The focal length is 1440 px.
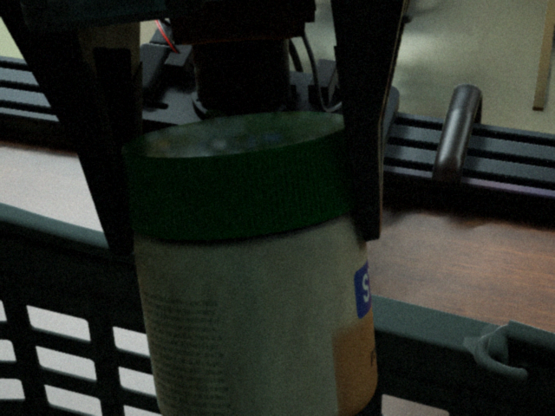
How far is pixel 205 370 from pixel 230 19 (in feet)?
1.562

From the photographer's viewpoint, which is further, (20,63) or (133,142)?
(20,63)

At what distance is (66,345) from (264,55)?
0.372 meters

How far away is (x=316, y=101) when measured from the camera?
95.3cm

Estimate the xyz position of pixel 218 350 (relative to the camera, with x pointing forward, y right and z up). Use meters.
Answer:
(0.396, -0.016, -0.039)

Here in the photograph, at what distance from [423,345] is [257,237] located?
5.24 inches

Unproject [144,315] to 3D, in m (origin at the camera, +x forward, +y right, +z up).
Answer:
(0.417, -0.039, -0.031)

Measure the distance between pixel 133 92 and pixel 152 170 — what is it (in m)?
0.050

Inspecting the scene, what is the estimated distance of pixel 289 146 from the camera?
38.6 cm

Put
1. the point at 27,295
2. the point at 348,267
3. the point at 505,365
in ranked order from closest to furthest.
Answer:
the point at 348,267 < the point at 505,365 < the point at 27,295

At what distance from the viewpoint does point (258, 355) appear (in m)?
0.394

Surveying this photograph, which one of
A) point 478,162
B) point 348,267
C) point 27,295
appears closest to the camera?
point 348,267

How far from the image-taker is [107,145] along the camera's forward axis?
15.83 inches

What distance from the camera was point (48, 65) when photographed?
39.1cm

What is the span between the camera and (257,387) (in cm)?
39.6

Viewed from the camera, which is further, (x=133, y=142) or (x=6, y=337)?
(x=6, y=337)

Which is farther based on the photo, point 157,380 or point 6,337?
point 6,337

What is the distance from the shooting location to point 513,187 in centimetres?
91.4

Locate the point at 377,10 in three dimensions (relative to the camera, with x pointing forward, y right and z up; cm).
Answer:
(37.4, 2.6, 5.1)

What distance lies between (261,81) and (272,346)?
1.758 feet

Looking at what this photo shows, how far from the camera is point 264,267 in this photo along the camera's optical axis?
0.389m

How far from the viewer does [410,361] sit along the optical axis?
1.675ft

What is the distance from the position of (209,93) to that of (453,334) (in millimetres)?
455
